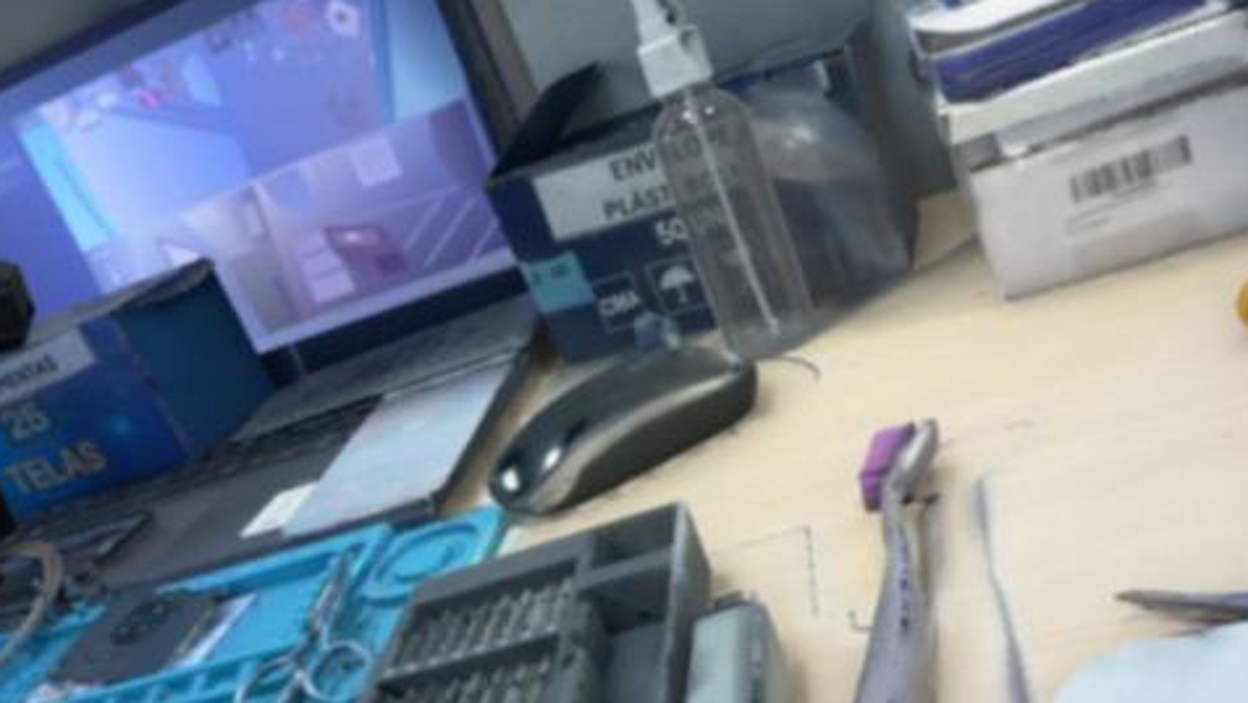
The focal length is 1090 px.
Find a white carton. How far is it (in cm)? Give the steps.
Pixel: (1238, 142)
Edges: (1129, 121), (1166, 256)
Size in the image = sqrt((1166 - 1129)^2 + (256 - 121)^2) = 140 px
Actual size: about 5.0 cm
Depth = focal length * actual size / size in the image = 1090 * 5.0 / 140 = 38.9 cm
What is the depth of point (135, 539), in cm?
51.7
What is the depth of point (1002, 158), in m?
0.383
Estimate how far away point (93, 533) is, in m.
0.545
